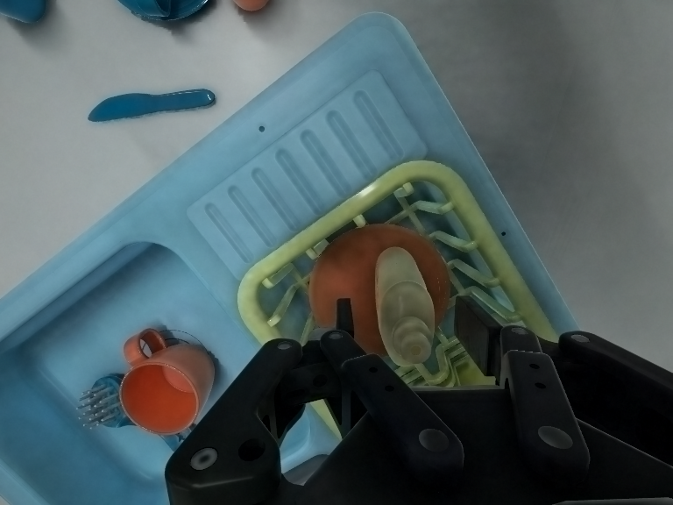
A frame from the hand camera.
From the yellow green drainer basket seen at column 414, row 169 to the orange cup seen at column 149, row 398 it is 0.256 m.
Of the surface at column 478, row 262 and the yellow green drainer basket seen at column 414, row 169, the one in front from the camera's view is the yellow green drainer basket seen at column 414, row 169.
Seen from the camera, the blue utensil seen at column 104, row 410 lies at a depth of 0.246 m.
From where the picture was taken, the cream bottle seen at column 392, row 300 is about 0.162 m away.
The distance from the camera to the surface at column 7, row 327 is 0.199 m.
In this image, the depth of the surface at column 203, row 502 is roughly 0.066 m.
